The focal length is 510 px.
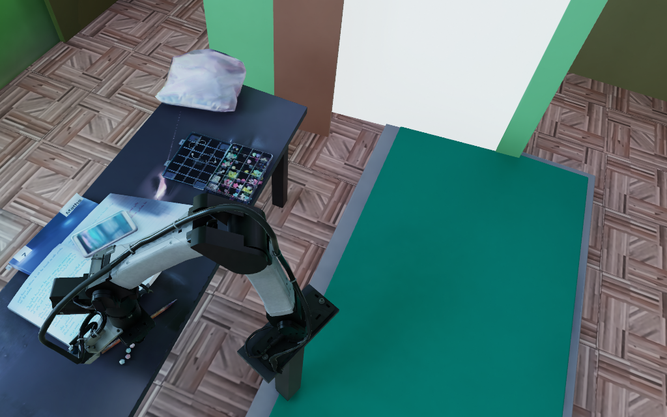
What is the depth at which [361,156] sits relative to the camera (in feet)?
6.74

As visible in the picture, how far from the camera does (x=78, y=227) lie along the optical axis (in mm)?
1197

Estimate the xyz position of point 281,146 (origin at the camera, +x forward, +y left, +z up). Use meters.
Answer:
(1.455, 0.150, 0.176)

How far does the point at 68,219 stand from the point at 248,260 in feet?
2.25

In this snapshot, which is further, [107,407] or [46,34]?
[46,34]

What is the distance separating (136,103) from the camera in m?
2.12

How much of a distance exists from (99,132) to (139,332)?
4.288ft

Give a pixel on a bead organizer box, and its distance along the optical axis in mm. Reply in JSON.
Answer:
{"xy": [208, 172], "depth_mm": 1375}

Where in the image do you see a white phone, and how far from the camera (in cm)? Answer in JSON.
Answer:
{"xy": [96, 242], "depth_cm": 117.1}

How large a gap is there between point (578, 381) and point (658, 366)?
0.936ft

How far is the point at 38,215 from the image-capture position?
176.2 centimetres

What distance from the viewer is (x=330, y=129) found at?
6.983 ft

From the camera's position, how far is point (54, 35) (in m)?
2.27

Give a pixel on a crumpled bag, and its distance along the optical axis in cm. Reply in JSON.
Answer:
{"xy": [198, 73], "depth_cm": 146.9}

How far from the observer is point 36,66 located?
7.236ft

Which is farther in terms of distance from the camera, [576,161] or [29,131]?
[576,161]

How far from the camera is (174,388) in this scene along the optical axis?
145.9cm

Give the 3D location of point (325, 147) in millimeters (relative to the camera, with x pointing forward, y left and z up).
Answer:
(2066, 33, 248)

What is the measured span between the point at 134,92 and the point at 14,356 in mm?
1383

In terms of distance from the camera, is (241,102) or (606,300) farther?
(606,300)
